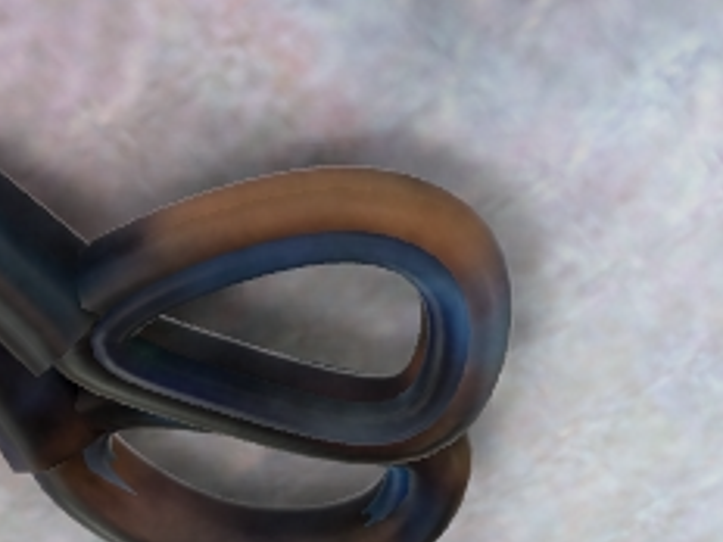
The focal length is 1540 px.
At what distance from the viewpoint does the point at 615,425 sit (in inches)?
9.49

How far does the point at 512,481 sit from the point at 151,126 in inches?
3.24

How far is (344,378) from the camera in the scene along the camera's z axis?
217mm

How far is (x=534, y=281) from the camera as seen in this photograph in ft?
0.74

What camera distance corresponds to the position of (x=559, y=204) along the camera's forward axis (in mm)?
220

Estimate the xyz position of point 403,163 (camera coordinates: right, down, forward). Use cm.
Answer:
(0.6, -1.5, 21.4)

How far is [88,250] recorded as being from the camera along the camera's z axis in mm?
204

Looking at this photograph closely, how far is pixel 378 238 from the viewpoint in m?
0.20

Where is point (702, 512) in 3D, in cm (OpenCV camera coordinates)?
(5.7, 4.0, 25.3)

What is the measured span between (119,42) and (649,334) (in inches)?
3.52

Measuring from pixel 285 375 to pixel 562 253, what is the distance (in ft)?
0.14

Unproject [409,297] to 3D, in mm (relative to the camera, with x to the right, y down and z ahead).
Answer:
(7, 4, 225)

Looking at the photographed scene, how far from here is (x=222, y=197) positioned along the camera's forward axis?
20.2 cm

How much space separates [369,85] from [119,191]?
3.7 centimetres

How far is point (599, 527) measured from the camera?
252 mm

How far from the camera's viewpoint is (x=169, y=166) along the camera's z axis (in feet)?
0.70
